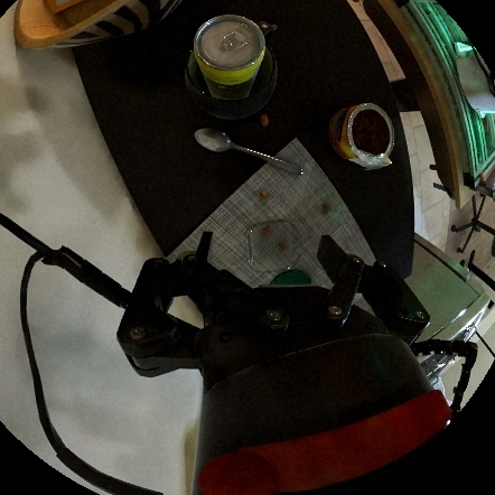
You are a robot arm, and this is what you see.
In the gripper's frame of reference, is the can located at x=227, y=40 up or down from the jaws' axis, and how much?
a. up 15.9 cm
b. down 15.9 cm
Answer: a
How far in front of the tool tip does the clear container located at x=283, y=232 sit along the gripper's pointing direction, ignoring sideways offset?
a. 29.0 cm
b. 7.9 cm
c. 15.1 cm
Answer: c
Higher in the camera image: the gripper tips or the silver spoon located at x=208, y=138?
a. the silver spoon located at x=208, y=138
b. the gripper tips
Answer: a
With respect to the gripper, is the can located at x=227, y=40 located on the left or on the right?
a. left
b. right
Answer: a
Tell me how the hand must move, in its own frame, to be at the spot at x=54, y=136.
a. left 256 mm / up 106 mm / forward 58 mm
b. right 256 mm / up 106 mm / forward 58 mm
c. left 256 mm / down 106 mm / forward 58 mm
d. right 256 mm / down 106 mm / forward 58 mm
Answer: a
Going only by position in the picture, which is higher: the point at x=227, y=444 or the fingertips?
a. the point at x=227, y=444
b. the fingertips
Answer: b
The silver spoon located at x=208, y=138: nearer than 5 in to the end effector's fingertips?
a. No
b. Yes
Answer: a
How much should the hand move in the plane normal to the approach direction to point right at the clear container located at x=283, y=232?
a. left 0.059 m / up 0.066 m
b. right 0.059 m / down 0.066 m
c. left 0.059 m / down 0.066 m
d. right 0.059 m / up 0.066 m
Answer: b
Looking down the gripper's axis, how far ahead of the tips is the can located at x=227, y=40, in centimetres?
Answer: 0.6 cm.
